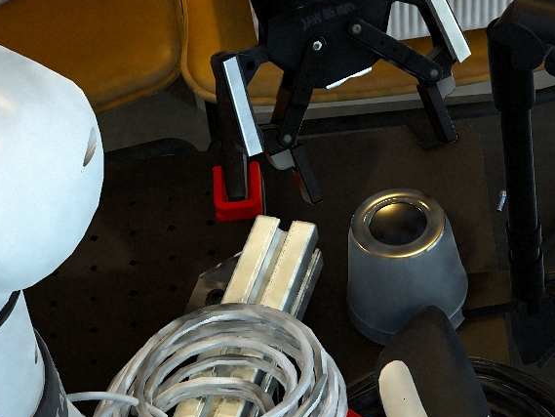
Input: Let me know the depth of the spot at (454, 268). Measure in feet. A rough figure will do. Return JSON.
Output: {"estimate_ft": 4}
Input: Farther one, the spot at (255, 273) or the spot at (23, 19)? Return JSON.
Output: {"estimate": "spot at (23, 19)"}
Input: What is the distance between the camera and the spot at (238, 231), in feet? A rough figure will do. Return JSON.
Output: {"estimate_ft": 5}
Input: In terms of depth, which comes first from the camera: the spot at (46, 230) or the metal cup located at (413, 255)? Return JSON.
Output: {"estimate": "spot at (46, 230)"}
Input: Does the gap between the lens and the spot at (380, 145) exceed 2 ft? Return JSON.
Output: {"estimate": true}
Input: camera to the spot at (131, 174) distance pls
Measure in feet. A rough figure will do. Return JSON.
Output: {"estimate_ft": 5}
